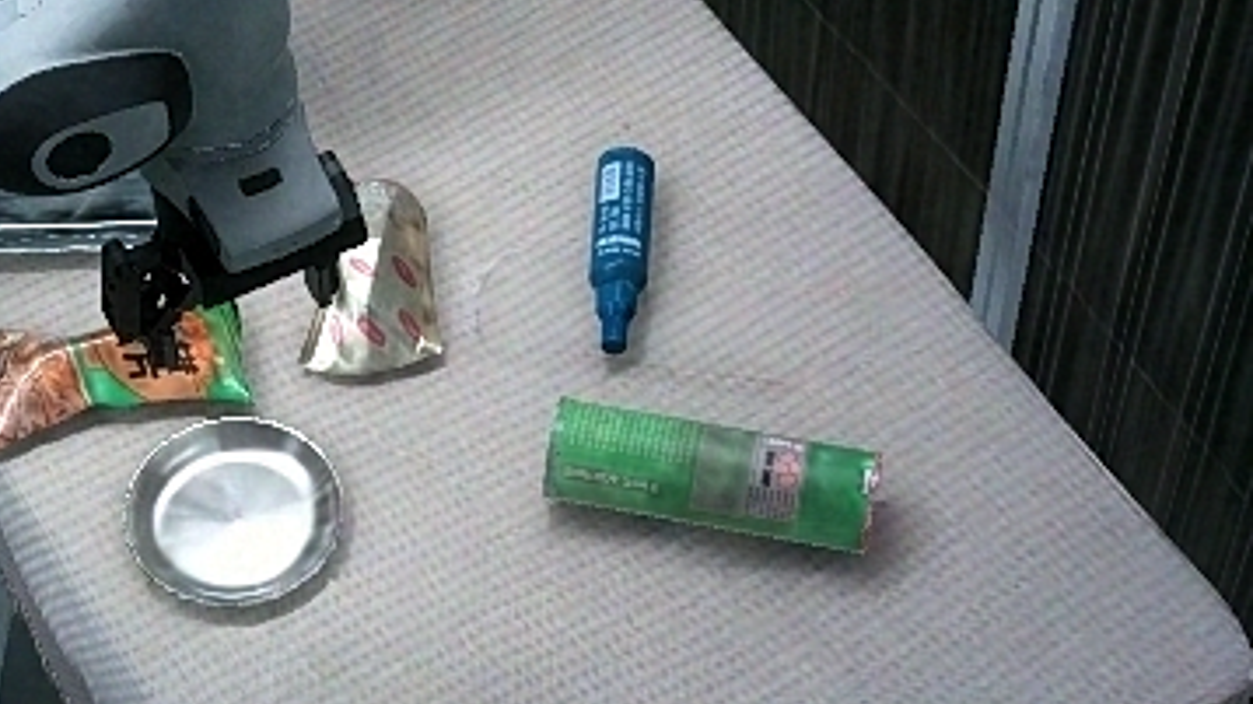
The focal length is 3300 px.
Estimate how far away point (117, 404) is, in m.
2.141
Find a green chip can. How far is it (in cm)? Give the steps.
Location: (701, 488)
Opposite edges: (560, 448), (874, 503)
Size in the image = sqrt((874 - 560)^2 + (503 - 448)^2) = 319 px
True size: about 19.6 cm
Depth = focal length * true size / size in the image = 3300 * 19.6 / 319 = 202.8 cm
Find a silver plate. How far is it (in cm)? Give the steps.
Location: (260, 537)
Opposite edges: (123, 511), (342, 511)
Size in the image = 342 - 123 = 219 px
True size: about 13.9 cm
Depth = focal length * true size / size in the image = 3300 * 13.9 / 219 = 209.5 cm
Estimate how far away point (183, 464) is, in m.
2.130
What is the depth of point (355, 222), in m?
1.657
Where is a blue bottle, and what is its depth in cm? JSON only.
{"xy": [610, 236], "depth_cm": 217.5}
